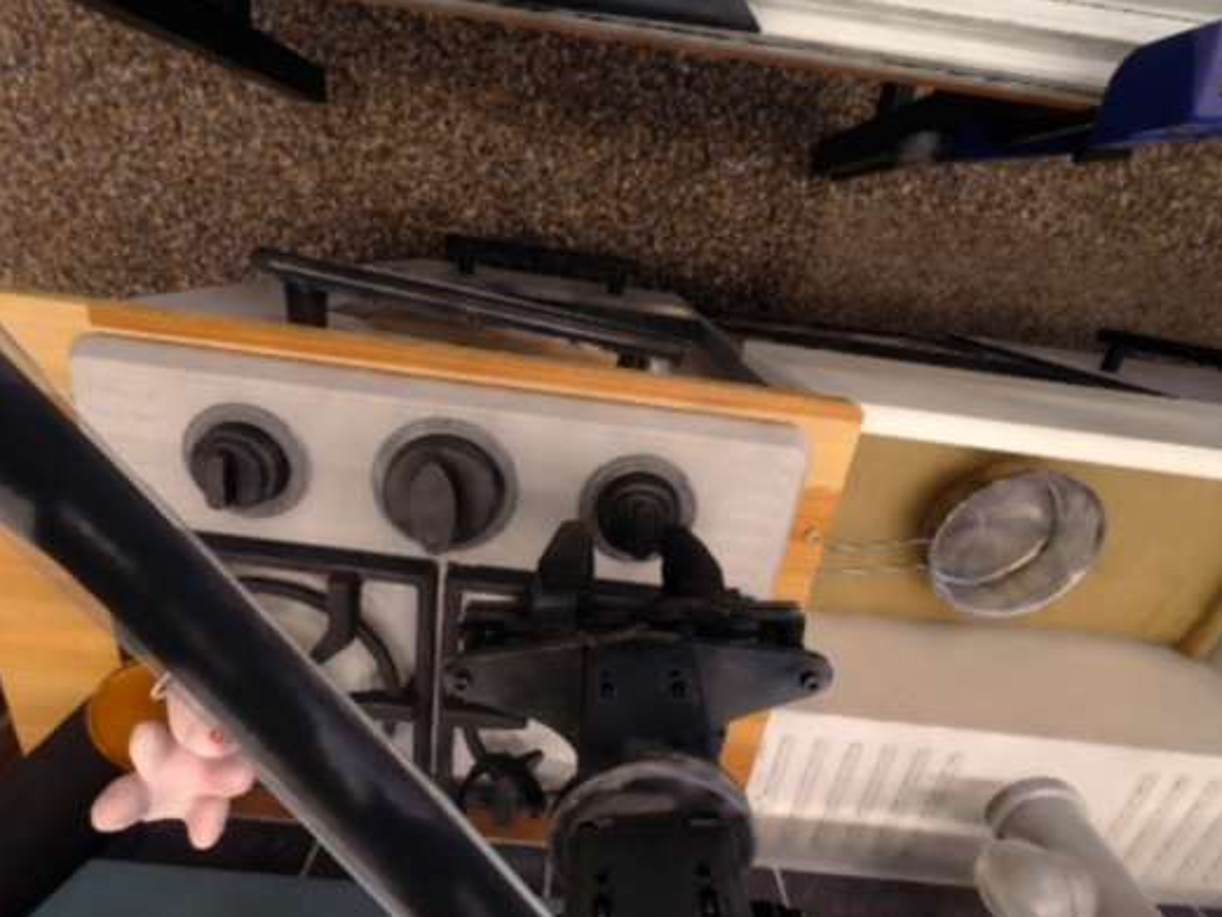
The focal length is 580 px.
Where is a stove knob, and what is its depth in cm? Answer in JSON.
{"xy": [625, 503], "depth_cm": 22.1}
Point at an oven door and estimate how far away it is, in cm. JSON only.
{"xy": [589, 294], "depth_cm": 56.2}
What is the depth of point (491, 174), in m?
0.680
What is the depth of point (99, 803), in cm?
20.5
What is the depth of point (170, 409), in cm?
22.3
